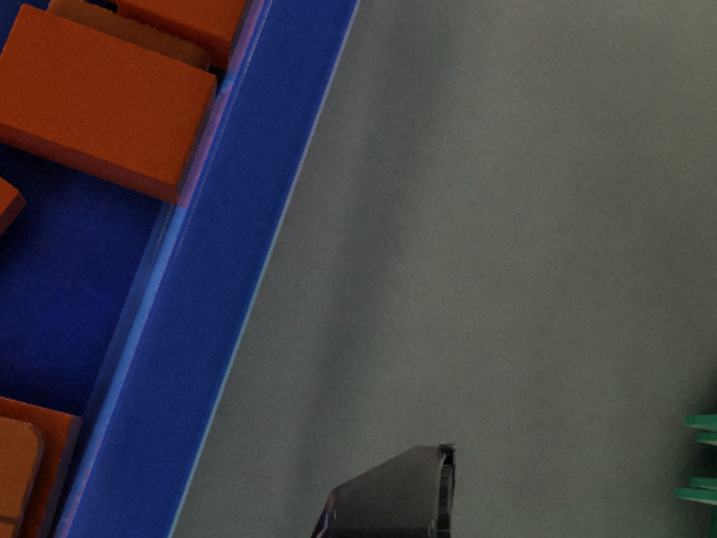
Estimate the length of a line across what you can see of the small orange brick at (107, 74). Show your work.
Actual size ≈ 2.6 cm
Opposite edges: (73, 168), (128, 18)
Size in the image = sqrt((128 - 73)^2 + (168 - 18)^2) = 160 px
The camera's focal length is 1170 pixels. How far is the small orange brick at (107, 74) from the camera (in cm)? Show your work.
Distance from the camera = focal length * actual size / size in the image = 1170 * 2.6 / 160 = 19.0 cm
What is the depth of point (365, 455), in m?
0.20
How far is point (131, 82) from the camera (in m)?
0.18
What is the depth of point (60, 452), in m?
0.17
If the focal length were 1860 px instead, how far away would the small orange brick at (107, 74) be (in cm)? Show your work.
Distance from the camera = focal length * actual size / size in the image = 1860 * 2.6 / 160 = 30.2 cm
